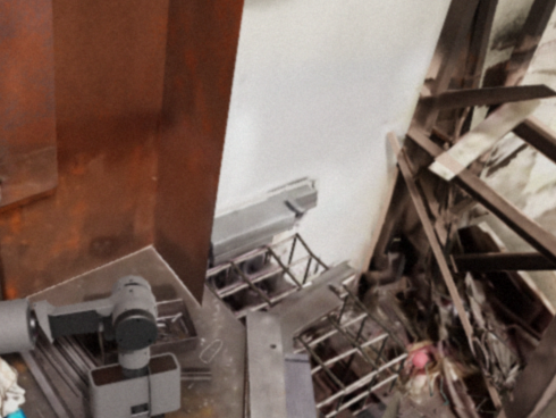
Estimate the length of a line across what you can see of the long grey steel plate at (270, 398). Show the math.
True size: about 7.0 cm
Edge pixels: (248, 400), (285, 398)
Apparent size = sqrt((285 - 248)^2 + (400 - 398)^2) = 37 px
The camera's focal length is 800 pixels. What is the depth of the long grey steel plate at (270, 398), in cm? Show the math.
Distance from the camera = focal length * true size / apparent size = 800 * 7.0 / 37 = 151.4 cm
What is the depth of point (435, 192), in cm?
243.4
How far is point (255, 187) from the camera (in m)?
2.00
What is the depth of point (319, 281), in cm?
185.8
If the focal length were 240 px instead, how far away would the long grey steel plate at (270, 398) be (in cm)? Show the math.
Distance from the camera = focal length * true size / apparent size = 240 * 7.0 / 37 = 45.4 cm
